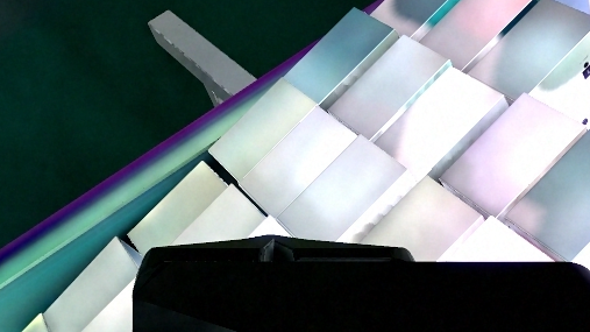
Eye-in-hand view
wrist cam: the surface at x=22, y=317 above or below the jaws' center line, how far
Shift 150 mm down to line up.

Does the surface at x=424, y=170 lie closer than 90 mm to the tips of the claw? (yes/no)
no

How far away does the surface at x=69, y=214 sit from the point where this was shot?
Estimated at 489 mm.

How much approach distance remains between the fingertips and the surface at x=22, y=317?
Roughly 246 mm.

Tell me the sideways distance I'd have to cover to line up with the surface at x=69, y=214.
Approximately 116 mm left.

